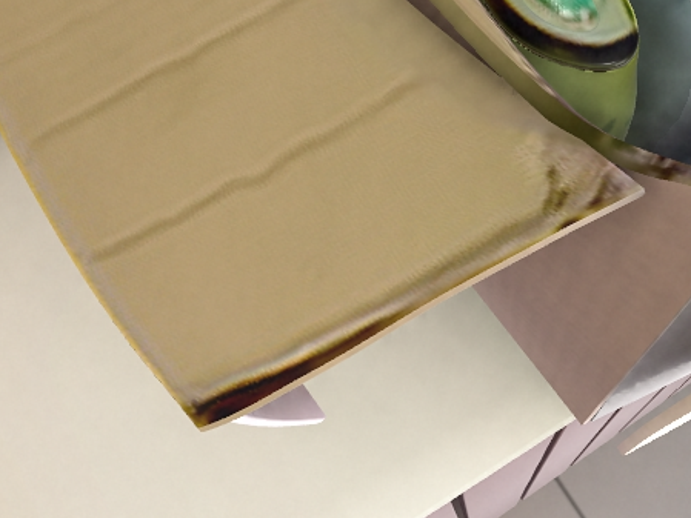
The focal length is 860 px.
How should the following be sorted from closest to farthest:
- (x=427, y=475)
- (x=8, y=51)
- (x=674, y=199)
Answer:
(x=674, y=199) < (x=8, y=51) < (x=427, y=475)

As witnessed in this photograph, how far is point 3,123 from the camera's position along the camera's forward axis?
23.1 centimetres

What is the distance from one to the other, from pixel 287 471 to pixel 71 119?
0.201 metres

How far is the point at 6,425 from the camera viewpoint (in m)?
0.402

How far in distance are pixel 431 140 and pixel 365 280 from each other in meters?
0.036

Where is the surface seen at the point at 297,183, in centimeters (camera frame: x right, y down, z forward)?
(-1.1, -1.8, 20.7)

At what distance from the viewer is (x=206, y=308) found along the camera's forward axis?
0.667 feet

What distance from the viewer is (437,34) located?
20.7cm

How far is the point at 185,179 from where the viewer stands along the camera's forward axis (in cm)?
21.5

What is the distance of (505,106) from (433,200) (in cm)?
2.7

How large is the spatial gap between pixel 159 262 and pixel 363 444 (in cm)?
19.0

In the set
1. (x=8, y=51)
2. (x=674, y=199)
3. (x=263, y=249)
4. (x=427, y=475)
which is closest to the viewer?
(x=674, y=199)

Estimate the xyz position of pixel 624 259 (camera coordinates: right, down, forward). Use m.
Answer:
(0.072, 0.000, 0.217)

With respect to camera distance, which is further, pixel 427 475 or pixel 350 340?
pixel 427 475

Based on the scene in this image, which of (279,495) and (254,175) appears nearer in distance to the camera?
(254,175)

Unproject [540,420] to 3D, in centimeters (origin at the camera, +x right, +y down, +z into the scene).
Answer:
(8.5, 7.0, 36.6)

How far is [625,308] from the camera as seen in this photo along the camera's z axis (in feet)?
0.778

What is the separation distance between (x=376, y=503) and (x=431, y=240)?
20.3cm

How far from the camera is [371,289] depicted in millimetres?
194

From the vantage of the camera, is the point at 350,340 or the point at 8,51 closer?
the point at 350,340

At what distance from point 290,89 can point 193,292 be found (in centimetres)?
5.5

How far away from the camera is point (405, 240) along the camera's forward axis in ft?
0.641

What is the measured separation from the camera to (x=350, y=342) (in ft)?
0.629
